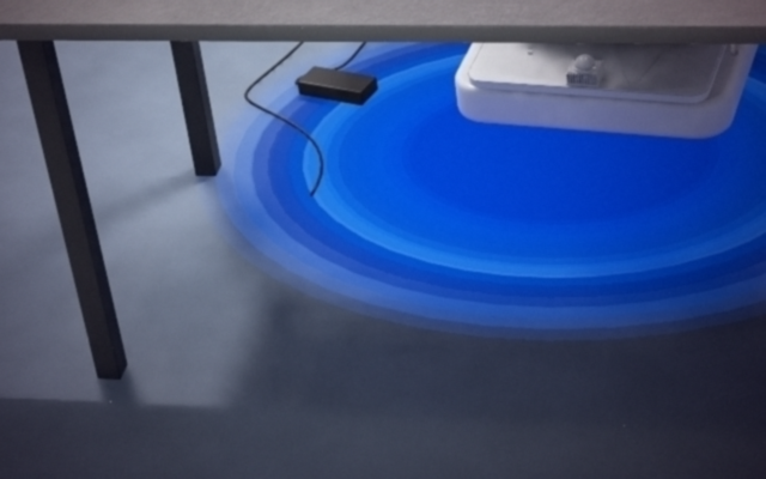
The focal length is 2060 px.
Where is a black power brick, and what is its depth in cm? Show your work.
Pixel: (356, 90)
Edges: (299, 79), (374, 92)
Apparent span = √((374 - 299)² + (92 - 79)²) = 76 px
True span ≈ 16.7 cm
Depth = focal length × true span / apparent span = 2060 × 16.7 / 76 = 452.7 cm
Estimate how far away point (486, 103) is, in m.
4.178
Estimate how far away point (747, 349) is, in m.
3.584
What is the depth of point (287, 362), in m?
3.695
